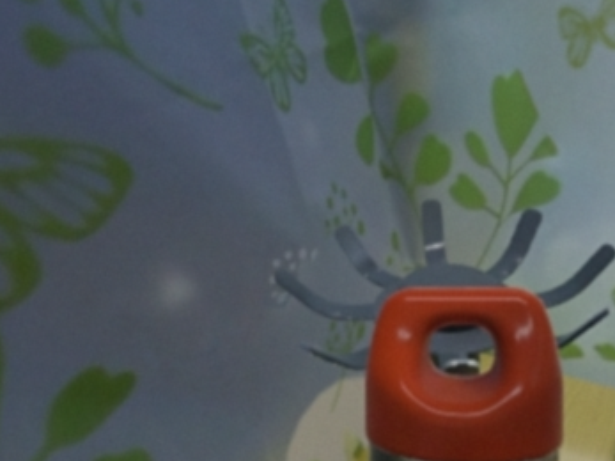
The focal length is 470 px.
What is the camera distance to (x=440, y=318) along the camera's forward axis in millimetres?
58

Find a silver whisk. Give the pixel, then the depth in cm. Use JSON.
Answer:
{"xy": [502, 438], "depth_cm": 4.5}

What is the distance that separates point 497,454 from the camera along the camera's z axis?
0.147 ft

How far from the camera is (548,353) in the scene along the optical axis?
0.050m

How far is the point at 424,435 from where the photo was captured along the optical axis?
4.8 cm

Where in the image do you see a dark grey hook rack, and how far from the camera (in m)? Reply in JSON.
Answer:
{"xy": [527, 231], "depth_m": 0.141}

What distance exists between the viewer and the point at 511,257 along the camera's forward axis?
0.462ft

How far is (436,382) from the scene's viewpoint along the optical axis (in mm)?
57
